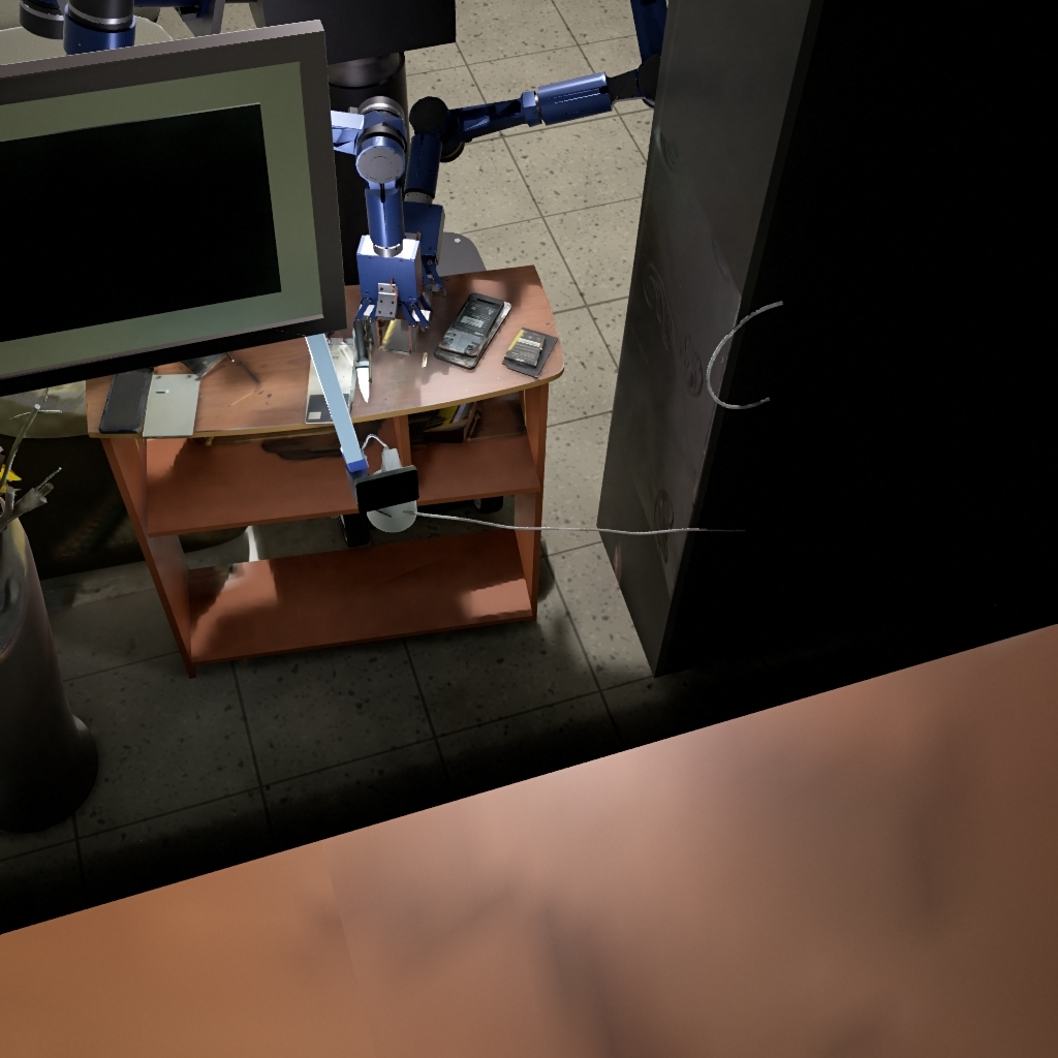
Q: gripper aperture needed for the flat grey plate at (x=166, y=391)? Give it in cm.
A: 8
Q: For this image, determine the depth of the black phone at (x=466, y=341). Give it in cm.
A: 206
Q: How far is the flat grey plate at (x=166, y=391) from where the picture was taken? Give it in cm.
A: 200
